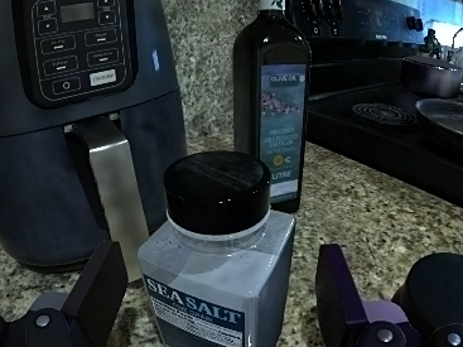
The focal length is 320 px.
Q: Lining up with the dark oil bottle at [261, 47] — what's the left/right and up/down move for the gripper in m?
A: right by 0.027; up by 0.070
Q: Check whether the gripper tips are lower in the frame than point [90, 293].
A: no
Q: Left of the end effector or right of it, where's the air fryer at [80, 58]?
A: left
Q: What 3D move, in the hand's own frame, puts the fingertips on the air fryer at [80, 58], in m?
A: left by 0.123; up by 0.071; forward by 0.142
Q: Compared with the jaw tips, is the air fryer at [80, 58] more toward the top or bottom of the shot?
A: top
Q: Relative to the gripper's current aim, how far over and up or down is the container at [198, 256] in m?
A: left by 0.013; down by 0.024
